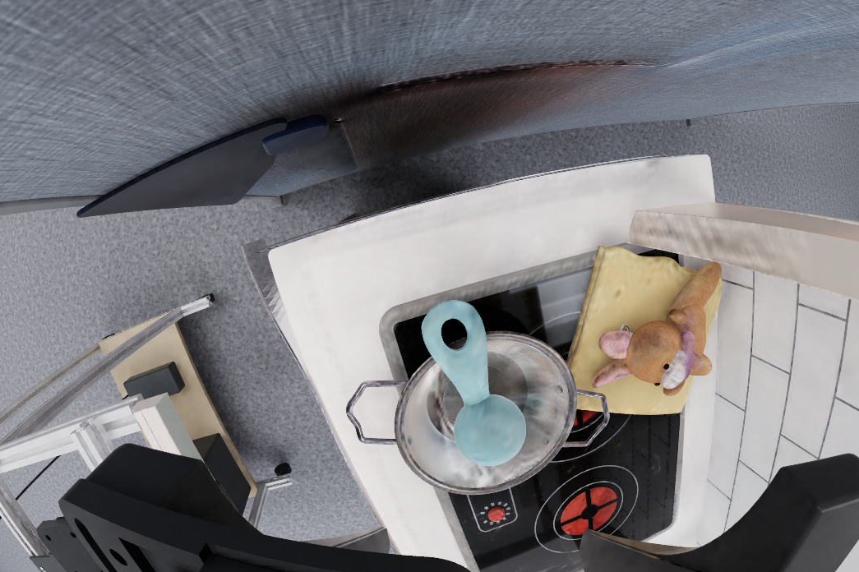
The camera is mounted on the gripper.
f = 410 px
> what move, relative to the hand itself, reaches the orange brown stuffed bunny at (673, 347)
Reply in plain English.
Roughly 0.110 m to the right, 0.036 m up and 0.100 m forward.
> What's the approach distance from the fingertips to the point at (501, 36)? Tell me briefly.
Still 0.113 m.
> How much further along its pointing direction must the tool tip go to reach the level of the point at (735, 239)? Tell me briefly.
0.055 m in the pointing direction.
